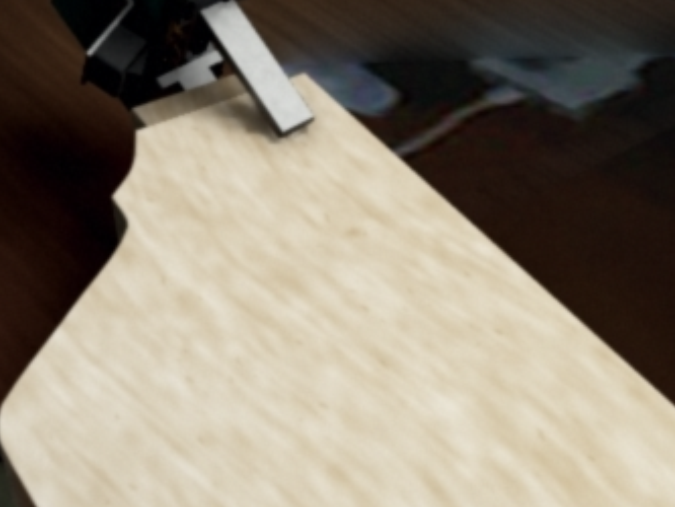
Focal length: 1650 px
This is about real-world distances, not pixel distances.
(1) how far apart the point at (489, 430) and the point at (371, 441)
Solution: 4.1 centimeters
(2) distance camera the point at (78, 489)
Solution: 55.7 centimeters
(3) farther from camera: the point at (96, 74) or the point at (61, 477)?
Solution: the point at (96, 74)
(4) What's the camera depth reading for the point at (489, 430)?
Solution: 57.1 centimeters
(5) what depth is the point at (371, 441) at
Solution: 56.9 centimeters
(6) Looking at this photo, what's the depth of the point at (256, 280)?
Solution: 64.2 centimeters
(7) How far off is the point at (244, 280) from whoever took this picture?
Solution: 64.2 centimeters
